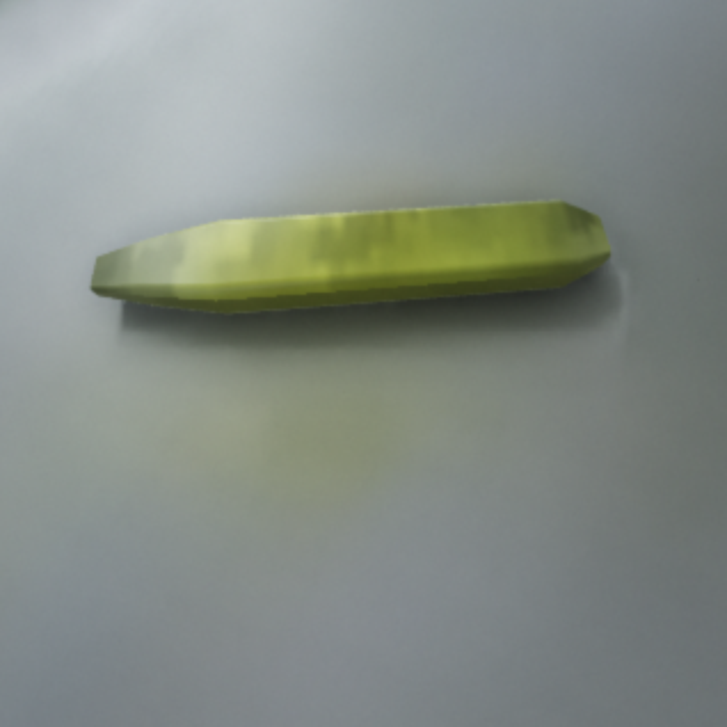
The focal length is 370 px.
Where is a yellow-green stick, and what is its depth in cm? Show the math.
Location: (312, 268)
Opposite edges: (91, 275), (608, 243)
Apparent span = √((608 − 91)² + (275 − 243)²) = 518 px
Physical span ≈ 12.1 cm
Depth = focal length × physical span ÷ apparent span = 370 × 12.1 ÷ 518 = 8.6 cm
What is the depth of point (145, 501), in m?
0.081
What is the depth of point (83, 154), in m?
0.118
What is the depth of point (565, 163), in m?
0.105
